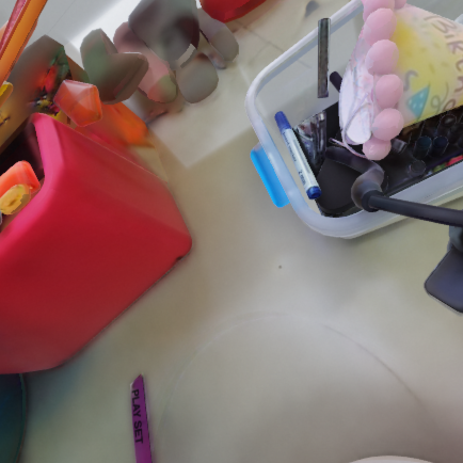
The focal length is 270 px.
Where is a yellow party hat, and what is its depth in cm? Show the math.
Position in the image: (400, 58)
Opposite edges: (372, 159), (451, 20)
Size in pixels = sqrt((451 - 372)^2 + (159 - 20)^2) = 160 px
Actual size ≈ 12.9 cm
Depth = focal length * actual size / size in pixels = 270 * 12.9 / 160 = 21.8 cm
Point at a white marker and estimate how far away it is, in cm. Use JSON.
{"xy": [296, 154], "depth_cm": 29.3}
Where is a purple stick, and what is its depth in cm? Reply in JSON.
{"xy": [138, 396], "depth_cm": 44.2}
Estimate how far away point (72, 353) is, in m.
0.50
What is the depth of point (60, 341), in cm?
43.4
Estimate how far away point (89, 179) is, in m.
0.26
